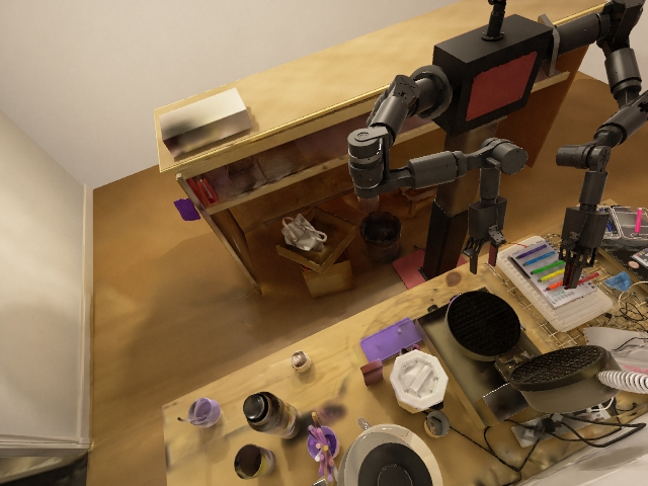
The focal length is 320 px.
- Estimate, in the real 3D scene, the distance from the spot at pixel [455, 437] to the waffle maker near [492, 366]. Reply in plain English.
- Measured point to point, the spot at pixel [455, 437] and the waffle maker near [492, 366] are 22.6 cm apart.
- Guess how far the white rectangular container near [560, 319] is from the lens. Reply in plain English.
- The white rectangular container near [560, 319] is at a depth of 96.0 cm.
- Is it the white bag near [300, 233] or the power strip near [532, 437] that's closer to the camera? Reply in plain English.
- Of the white bag near [300, 233] and the power strip near [532, 437], the camera is closer to the power strip.
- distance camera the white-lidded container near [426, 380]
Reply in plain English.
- Judging by eye, the white-lidded container near [426, 380] is 79.3 cm from the camera.
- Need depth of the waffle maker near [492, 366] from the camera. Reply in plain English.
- The z-distance from the camera to the waffle maker near [492, 366] is 88.6 cm.
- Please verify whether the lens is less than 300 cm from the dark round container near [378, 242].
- yes
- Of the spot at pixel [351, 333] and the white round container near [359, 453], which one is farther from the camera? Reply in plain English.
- Given the white round container near [359, 453] and the spot at pixel [351, 333], the farther one from the lens is the spot at pixel [351, 333].
